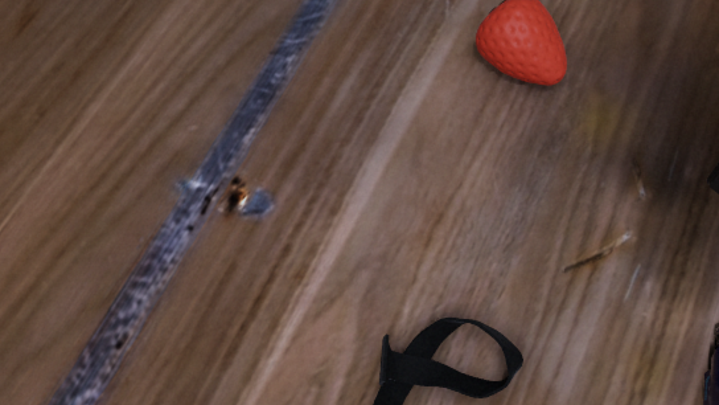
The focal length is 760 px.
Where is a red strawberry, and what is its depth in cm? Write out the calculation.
Position in the image: (521, 41)
Edges: (491, 9), (561, 79)
Span in pixels = sqrt((561 - 491)^2 + (79 - 9)^2) = 99 px
Physical span ≈ 5.2 cm
Depth = focal length * physical span / span in pixels = 760 * 5.2 / 99 = 39.9 cm
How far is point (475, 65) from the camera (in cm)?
42.9
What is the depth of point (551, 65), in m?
0.396
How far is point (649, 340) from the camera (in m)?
0.344
